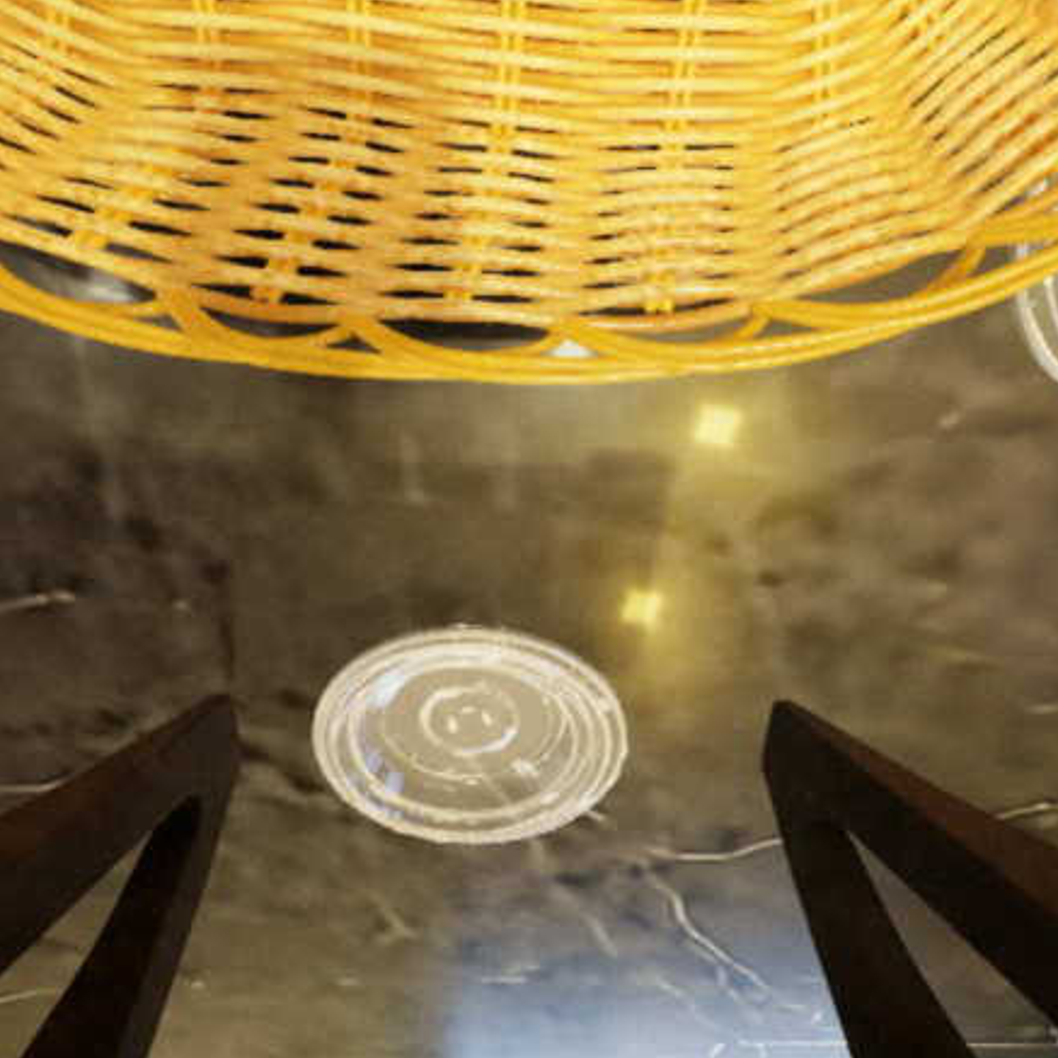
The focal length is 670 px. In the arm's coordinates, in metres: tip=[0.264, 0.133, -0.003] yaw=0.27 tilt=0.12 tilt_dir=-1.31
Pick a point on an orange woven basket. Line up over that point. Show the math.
Orange woven basket: at (773, 85)
Going straight down, the gripper lands at: (502, 510)
Offset right in the picture ~ 0.047 m
Offset up in the picture ~ 0.094 m
Picture right, in the arm's axes = (cos(yaw), sin(yaw)) = (cos(0.27), sin(0.27)) = (0.964, 0.267)
Picture up, in the arm's axes = (-sin(yaw), cos(yaw)) = (-0.267, 0.964)
Move = offset right * picture right + offset up * picture up = 0.047 * (0.964, 0.267) + 0.094 * (-0.267, 0.964) = (0.020, 0.103) m
Goal = tip + move = (0.264, 0.133) + (0.020, 0.103) = (0.284, 0.236) m
Length of the move = sqrt(0.020**2 + 0.103**2) = 0.105 m
Lined up before moving (within 0.02 m)? 0.105 >= 0.02, so no
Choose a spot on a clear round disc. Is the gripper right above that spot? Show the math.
Clear round disc: at (434, 751)
Going straight down, the gripper lands at: (502, 510)
Offset right in the picture ~ -0.020 m
Offset up in the picture ~ -0.089 m
Picture right, in the arm's axes = (cos(yaw), sin(yaw)) = (cos(0.27), sin(0.27)) = (0.964, 0.267)
Picture up, in the arm's axes = (-sin(yaw), cos(yaw)) = (-0.267, 0.964)
Move = offset right * picture right + offset up * picture up = -0.020 * (0.964, 0.267) + (-0.089) * (-0.267, 0.964) = (0.004, -0.091) m
Goal = tip + move = (0.264, 0.133) + (0.004, -0.091) = (0.268, 0.042) m
Length of the move = sqrt(0.004**2 + (-0.091)**2) = 0.091 m
Lined up (within 0.02 m)? 0.091 >= 0.02, so no
